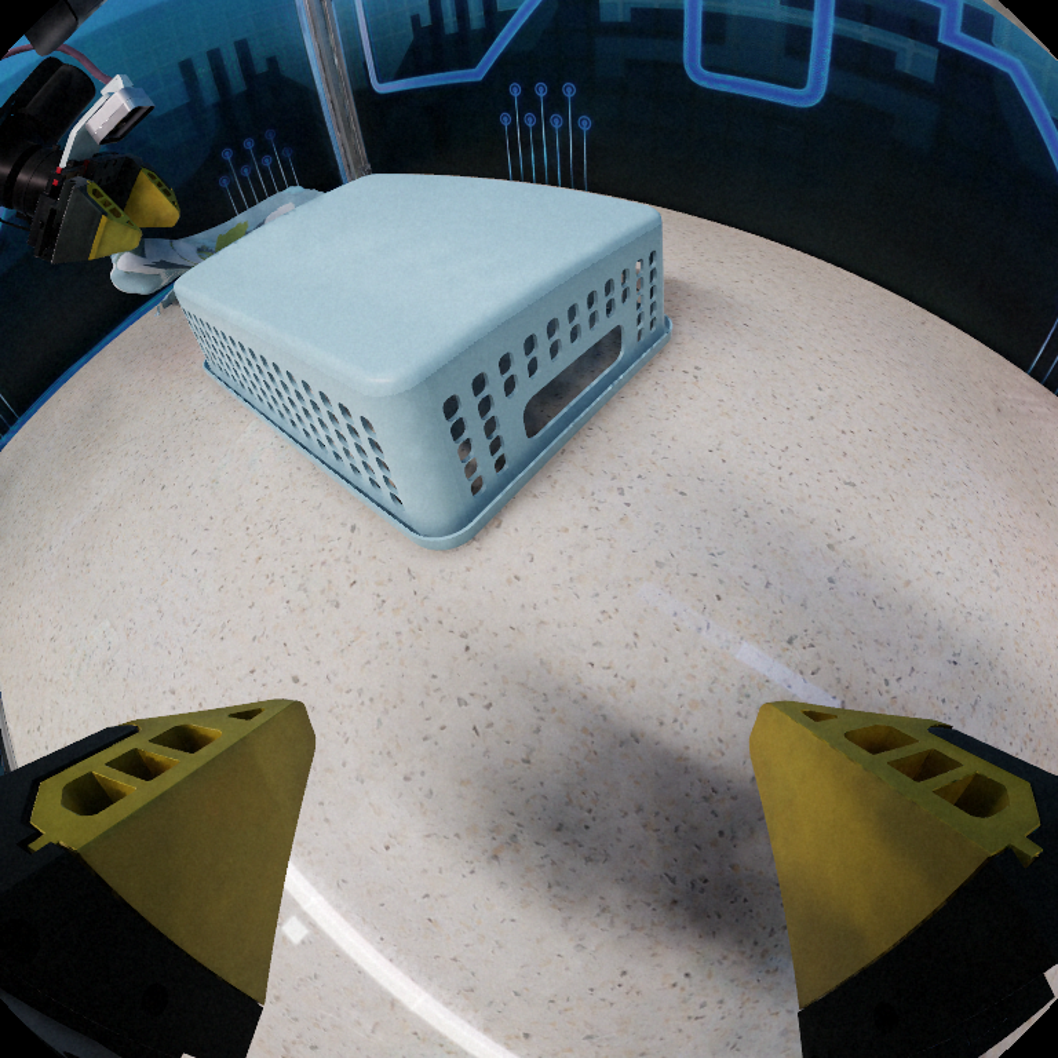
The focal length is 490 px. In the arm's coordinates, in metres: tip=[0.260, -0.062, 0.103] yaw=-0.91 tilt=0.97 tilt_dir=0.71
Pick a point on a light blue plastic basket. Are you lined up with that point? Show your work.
Light blue plastic basket: at (309, 296)
Where the gripper would land if lowered straight down: (546, 768)
Offset right in the picture ≈ -0.099 m
Offset up in the picture ≈ 0.172 m
Picture right, in the arm's axes = (cos(yaw), sin(yaw)) = (cos(-0.91), sin(-0.91)) = (0.614, -0.790)
Picture up, in the arm's axes = (-sin(yaw), cos(yaw)) = (0.790, 0.614)
Move = offset right * picture right + offset up * picture up = -0.099 * (0.614, -0.790) + 0.172 * (0.790, 0.614) = (0.075, 0.184) m
Goal = tip + move = (0.260, -0.062) + (0.075, 0.184) = (0.335, 0.122) m
Length of the move = sqrt(0.075^2 + 0.184^2) = 0.199 m
Lined up (within 0.02 m)? 0.199 >= 0.02, so no
